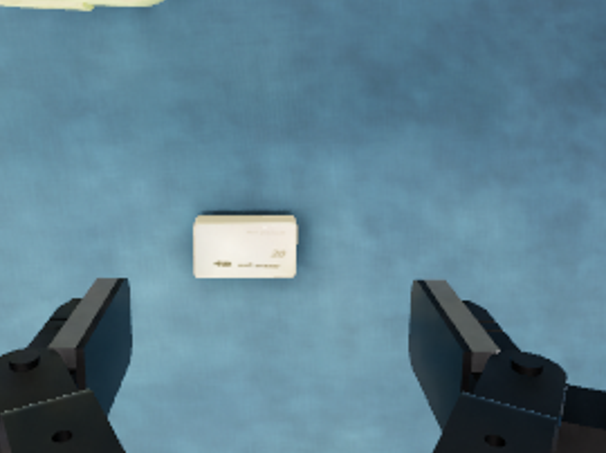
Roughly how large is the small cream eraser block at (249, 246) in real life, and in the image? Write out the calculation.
Physical size ≈ 4.3 cm
Opposite edges: (193, 246), (295, 246)
Size in the image = 295 − 193 = 102 px
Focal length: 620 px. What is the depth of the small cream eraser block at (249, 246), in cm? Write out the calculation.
Distance from the camera = focal length × physical size / size in the image = 620 × 4.3 / 102 = 26.1 cm
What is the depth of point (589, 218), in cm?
27.6
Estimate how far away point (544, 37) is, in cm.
26.0
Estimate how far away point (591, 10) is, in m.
0.26
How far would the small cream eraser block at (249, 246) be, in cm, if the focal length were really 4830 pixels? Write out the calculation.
Distance from the camera = focal length × physical size / size in the image = 4830 × 4.3 / 102 = 203.6 cm
